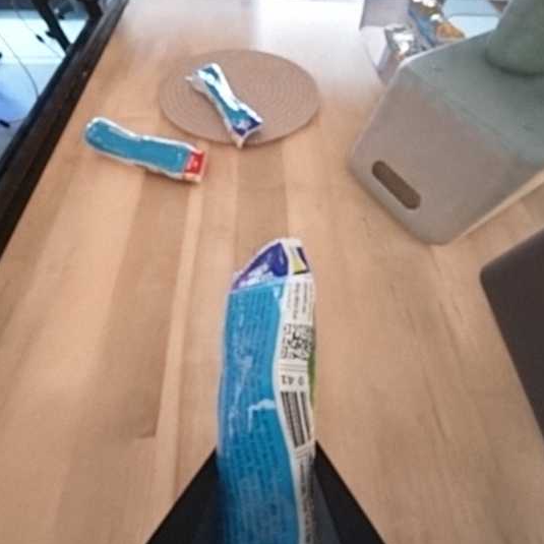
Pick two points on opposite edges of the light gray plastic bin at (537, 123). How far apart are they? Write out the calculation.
Real size ≈ 12.8 cm
Opposite edges: (435, 48), (530, 190)
Size in pixels = √((530 - 435)² + (190 - 48)²) = 171 px
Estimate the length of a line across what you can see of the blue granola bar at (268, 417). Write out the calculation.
Real size ≈ 3.2 cm
Opposite edges: (216, 417), (315, 417)
Size in pixels = 315 - 216 = 99 px
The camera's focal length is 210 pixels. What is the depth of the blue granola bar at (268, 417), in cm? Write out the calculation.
Depth = focal length × real size / size in pixels = 210 × 3.2 / 99 = 6.8 cm
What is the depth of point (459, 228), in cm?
17.1
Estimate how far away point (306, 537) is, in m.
0.060
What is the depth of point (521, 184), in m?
0.135
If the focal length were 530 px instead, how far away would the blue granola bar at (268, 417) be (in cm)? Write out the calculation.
Depth = focal length × real size / size in pixels = 530 × 3.2 / 99 = 17.1 cm
